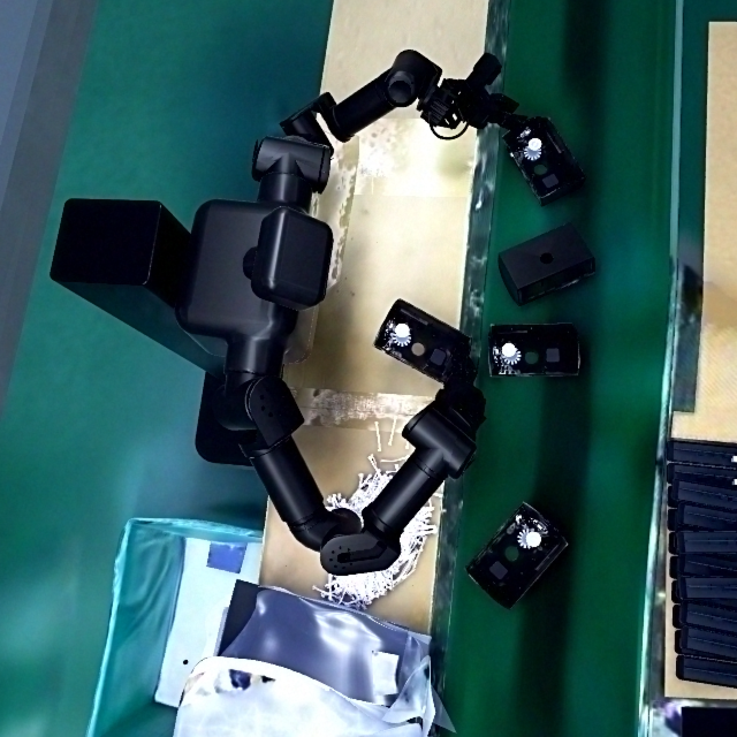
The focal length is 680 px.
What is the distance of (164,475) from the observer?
242.9cm

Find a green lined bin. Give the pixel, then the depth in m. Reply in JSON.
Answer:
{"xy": [144, 559], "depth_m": 2.104}

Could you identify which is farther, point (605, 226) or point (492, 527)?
point (605, 226)

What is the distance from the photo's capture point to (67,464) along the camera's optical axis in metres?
2.491

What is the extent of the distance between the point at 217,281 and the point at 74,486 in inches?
64.63

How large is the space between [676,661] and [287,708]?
2.622 feet

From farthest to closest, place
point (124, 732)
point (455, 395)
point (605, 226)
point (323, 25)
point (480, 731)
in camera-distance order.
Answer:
point (323, 25)
point (124, 732)
point (605, 226)
point (480, 731)
point (455, 395)

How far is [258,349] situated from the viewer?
1.153 metres

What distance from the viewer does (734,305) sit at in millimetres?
1553

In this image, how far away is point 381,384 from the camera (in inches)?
64.05

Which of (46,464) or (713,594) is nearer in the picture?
(713,594)

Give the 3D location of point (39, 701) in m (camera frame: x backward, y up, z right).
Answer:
(-2.310, -1.135, -1.119)

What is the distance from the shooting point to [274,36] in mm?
2785

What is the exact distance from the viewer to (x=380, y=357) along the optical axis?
164.2 centimetres

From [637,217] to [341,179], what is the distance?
74.2cm

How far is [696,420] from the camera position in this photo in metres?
1.509

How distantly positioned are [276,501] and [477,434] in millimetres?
572

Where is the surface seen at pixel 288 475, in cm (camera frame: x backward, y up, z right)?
(-117.0, -18.4, -13.8)
